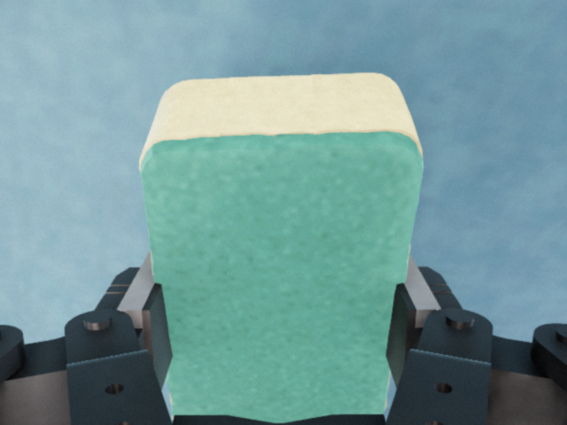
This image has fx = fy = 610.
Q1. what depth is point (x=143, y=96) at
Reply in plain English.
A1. Around 19.9 cm.

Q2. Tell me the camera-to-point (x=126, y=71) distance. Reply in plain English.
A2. About 19.3 cm.

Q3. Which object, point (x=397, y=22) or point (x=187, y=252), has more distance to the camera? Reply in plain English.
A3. point (x=397, y=22)

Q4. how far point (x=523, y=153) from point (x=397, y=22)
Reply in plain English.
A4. Close to 6.7 cm.

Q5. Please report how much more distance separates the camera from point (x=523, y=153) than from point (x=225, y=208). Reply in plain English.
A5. 9.2 cm farther.

